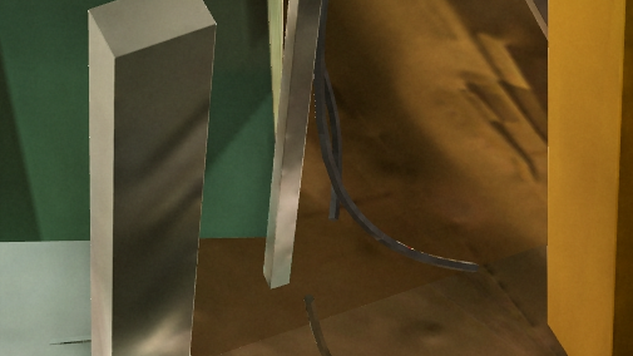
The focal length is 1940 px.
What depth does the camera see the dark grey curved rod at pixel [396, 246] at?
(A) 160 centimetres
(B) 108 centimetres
B
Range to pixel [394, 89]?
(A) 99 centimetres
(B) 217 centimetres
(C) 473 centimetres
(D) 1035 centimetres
B
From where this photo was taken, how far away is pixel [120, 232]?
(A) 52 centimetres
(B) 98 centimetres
B
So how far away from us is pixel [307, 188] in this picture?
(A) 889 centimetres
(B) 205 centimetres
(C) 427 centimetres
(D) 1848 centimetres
B
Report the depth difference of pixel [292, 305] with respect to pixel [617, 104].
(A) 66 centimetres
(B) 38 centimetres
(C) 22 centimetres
B
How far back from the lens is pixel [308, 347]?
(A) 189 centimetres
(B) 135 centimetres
A
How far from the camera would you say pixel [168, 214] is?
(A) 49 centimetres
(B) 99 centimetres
B
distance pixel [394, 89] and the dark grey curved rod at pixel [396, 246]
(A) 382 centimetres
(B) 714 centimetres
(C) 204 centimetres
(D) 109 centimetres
D
